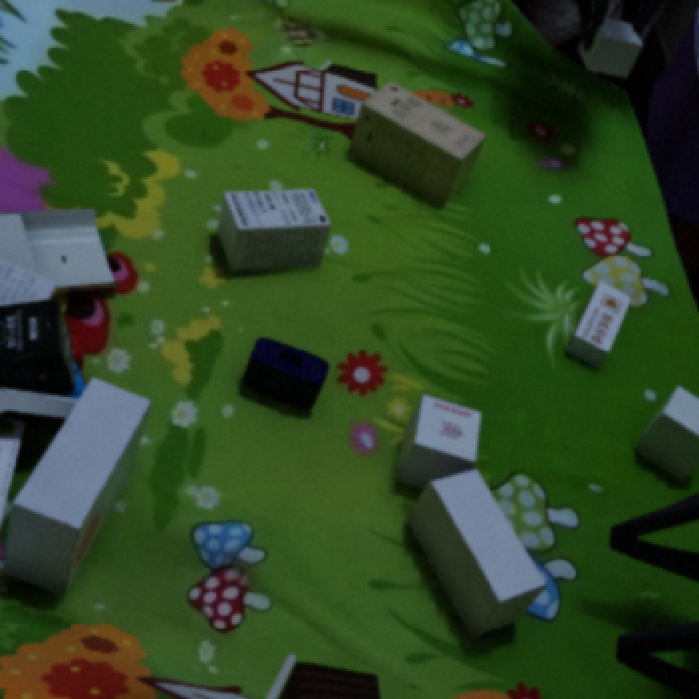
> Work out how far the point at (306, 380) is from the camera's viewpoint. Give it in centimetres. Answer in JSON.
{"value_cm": 58.4}
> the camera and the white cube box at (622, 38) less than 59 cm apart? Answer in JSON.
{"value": false}
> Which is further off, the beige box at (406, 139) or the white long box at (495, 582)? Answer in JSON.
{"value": "beige box"}
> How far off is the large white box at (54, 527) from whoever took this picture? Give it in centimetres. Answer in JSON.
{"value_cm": 43.2}
